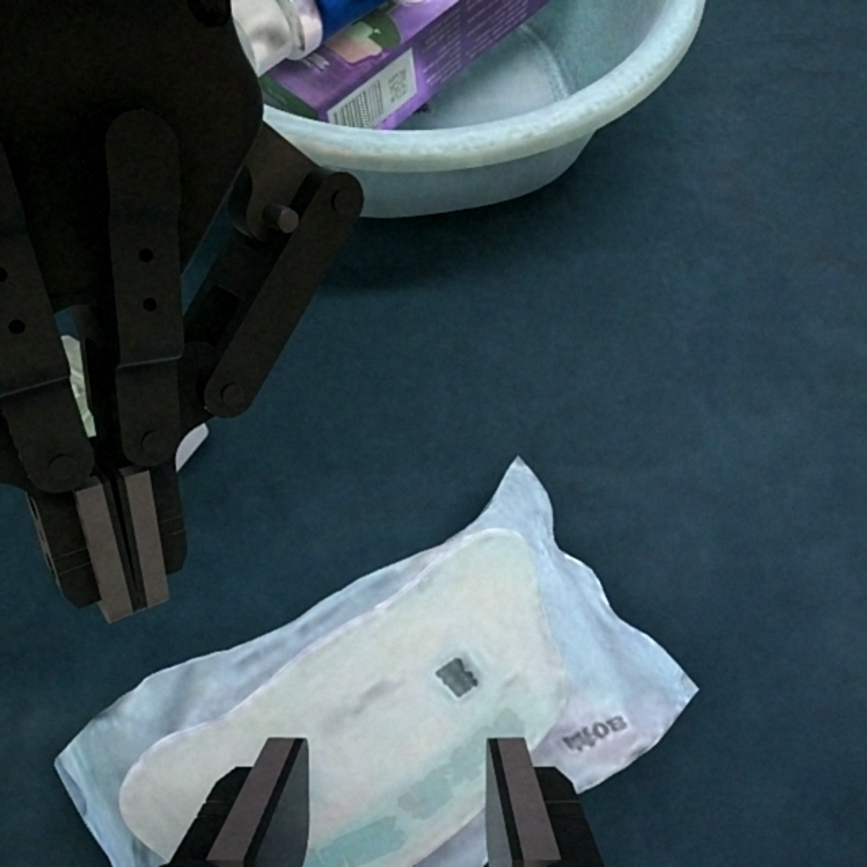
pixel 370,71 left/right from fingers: Left: 2 cm
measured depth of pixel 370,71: 31 cm
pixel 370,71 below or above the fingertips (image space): Above
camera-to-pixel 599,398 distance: 32 cm
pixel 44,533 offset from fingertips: Left: 7 cm, up: 4 cm, forward: 2 cm
